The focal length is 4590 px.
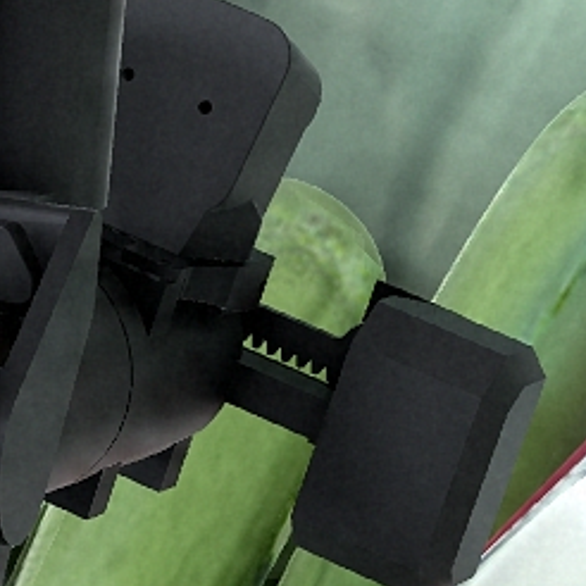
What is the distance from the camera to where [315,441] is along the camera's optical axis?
1.055 meters

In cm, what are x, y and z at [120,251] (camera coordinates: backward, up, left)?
(-102.6, 0.9, 3.9)

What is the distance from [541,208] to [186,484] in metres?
0.125

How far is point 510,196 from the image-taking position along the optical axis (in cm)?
128.6

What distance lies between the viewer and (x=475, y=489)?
104.0cm

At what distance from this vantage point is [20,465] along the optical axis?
909mm

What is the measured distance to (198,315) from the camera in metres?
1.039

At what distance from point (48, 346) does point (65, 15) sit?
0.076 meters

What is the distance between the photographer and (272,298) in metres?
1.276

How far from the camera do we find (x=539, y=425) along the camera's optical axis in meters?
1.266

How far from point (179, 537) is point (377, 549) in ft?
0.737

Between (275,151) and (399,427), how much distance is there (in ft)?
0.225

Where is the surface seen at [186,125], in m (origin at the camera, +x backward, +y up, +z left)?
(-1.028, 0.038, 0.024)

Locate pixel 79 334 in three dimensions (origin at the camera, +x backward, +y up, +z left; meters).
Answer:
(-0.937, -0.009, 0.043)

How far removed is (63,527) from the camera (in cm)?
127.4

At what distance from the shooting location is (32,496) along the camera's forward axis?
0.919 metres

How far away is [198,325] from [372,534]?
6.2 cm
